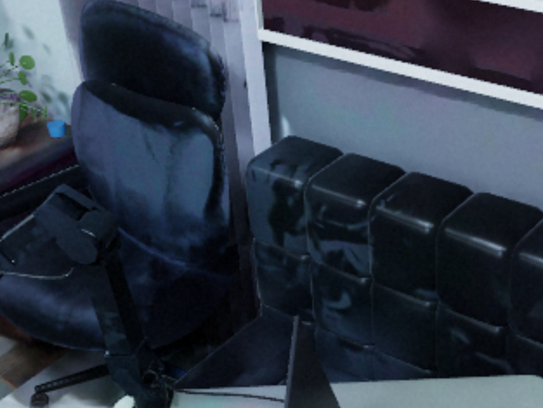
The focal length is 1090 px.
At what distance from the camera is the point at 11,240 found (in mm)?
1818

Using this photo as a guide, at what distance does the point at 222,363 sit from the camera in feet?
8.313

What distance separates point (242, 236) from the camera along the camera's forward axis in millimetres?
2903

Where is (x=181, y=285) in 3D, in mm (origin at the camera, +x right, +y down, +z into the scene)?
(-229, 209, 2801)

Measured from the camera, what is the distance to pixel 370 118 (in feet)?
8.336

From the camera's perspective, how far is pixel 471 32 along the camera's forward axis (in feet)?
7.170

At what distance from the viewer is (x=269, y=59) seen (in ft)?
8.746

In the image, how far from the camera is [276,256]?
8.322 feet

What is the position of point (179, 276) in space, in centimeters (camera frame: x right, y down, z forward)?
(-23.6, 18.9, 283.7)

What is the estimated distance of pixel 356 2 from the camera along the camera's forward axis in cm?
234.0

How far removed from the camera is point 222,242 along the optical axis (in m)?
2.693
